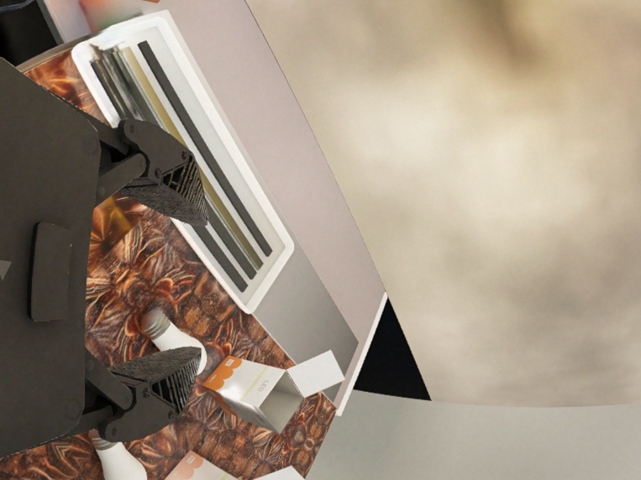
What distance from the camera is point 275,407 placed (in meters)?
0.316

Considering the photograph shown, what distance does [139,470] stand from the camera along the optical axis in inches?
8.05

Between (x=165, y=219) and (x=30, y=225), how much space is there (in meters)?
0.266

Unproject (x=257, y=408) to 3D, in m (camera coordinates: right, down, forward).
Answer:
(-0.057, 0.152, 0.264)

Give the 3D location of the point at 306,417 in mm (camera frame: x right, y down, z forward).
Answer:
(-22, 274, 453)

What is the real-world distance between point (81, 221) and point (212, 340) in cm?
29.6

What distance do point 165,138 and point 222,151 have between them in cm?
24.8

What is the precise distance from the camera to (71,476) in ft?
0.569

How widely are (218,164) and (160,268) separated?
13.3cm

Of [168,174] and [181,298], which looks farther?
[181,298]

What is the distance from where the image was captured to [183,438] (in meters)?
0.281

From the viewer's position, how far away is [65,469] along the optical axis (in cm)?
17.1

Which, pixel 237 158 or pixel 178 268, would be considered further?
pixel 237 158

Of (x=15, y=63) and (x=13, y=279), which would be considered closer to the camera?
(x=13, y=279)

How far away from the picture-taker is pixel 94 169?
6.9 centimetres

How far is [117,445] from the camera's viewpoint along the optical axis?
0.201 metres

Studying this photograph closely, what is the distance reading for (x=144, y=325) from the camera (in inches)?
9.99
